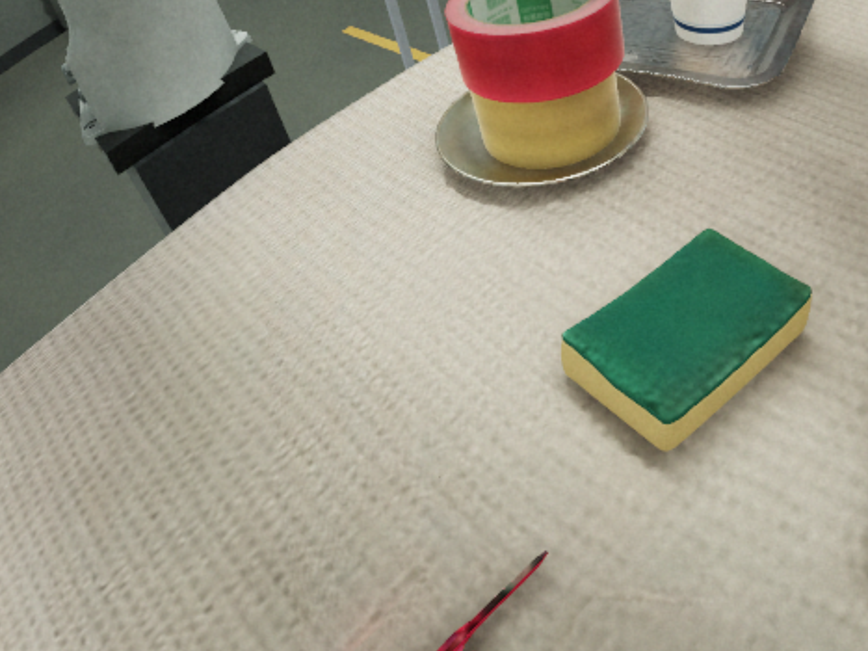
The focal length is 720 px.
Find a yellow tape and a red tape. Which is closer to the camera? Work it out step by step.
Yellow tape: pixel (554, 123), depth ~ 41.4 cm
Red tape: pixel (575, 25), depth ~ 36.8 cm
Comparison: 36.8 < 41.4
Closer to the camera: red tape
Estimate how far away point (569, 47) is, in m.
0.375
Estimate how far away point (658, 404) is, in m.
0.275
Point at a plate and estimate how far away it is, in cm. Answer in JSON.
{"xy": [471, 162], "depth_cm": 45.4}
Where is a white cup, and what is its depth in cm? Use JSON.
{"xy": [701, 12], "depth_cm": 49.3}
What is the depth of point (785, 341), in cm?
30.9
